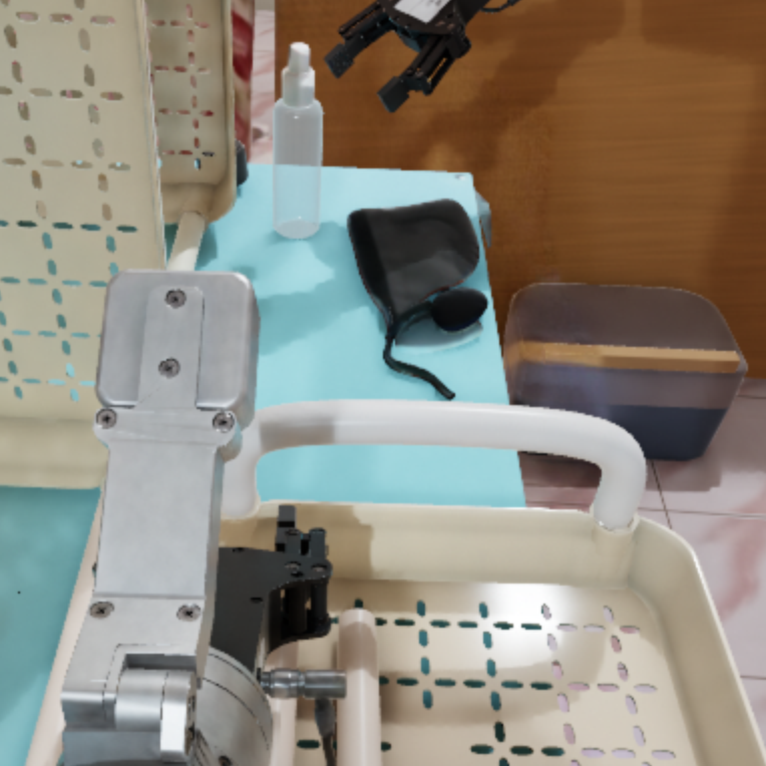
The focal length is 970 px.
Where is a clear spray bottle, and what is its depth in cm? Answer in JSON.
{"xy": [307, 121], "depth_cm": 69.7}
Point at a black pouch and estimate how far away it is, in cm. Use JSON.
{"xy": [384, 247], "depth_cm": 72.6}
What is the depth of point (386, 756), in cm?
42.0
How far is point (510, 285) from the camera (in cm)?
172.5
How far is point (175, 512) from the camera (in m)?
0.246
